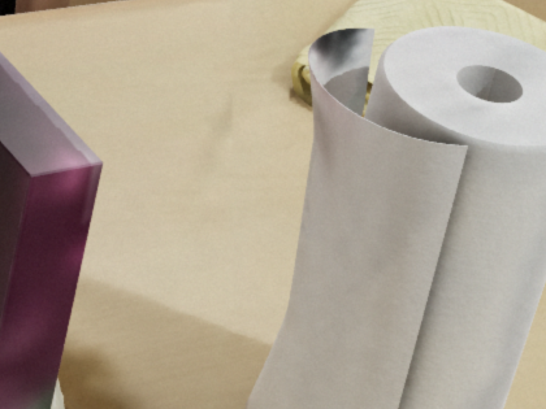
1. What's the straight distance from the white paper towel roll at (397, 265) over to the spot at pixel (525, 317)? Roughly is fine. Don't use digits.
eleven centimetres
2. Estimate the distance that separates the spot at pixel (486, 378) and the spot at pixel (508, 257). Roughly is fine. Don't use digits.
ten centimetres
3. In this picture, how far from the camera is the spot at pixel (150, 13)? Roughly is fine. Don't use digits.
two hundred thirty-three centimetres
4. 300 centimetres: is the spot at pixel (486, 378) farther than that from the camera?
no
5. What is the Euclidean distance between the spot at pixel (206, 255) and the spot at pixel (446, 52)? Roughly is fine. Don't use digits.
thirty-five centimetres
